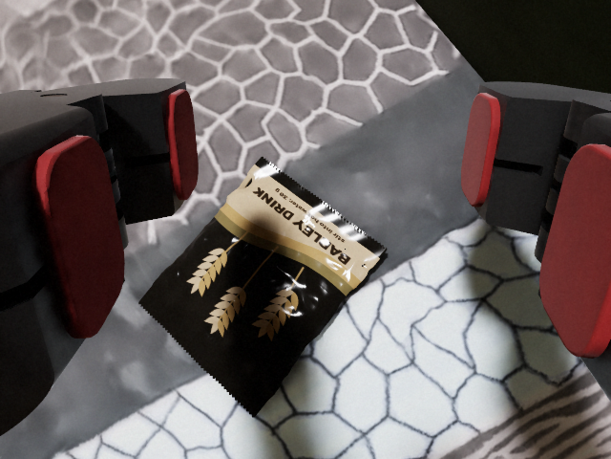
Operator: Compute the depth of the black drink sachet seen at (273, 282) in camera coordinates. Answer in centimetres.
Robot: about 24.8 centimeters
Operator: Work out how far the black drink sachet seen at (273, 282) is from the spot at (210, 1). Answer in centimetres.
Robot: about 23.4 centimeters
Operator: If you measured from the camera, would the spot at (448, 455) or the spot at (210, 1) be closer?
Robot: the spot at (448, 455)
